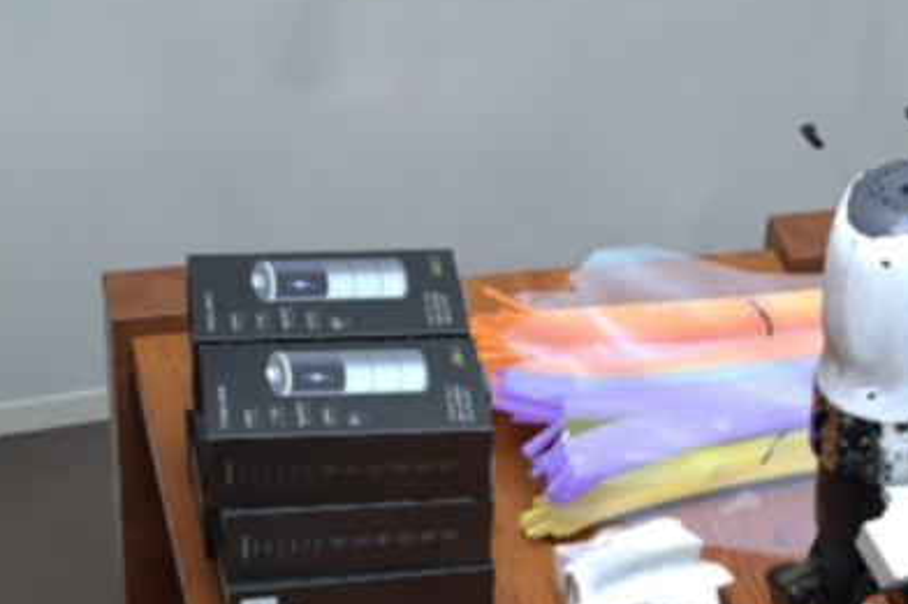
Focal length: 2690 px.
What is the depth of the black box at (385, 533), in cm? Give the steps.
Real size ≈ 18.3 cm
Endpoints: (220, 552), (492, 522)
Size in the image = √((492 − 220)² + (552 − 522)²) = 274 px
Distance from the camera = focal length × real size ÷ size in the image = 2690 × 18.3 ÷ 274 = 179.7 cm
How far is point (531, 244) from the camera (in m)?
3.224
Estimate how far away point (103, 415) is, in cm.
315.4
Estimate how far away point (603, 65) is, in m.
3.093
